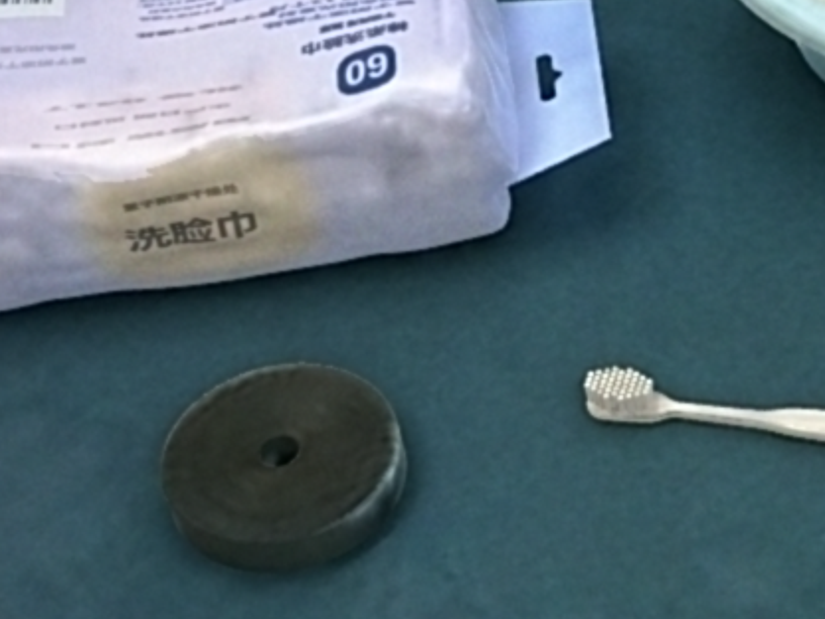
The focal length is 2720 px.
The black round disc width?
[a] 170 millimetres [b] 334 millimetres [c] 657 millimetres [d] 86 millimetres
Answer:
[d] 86 millimetres
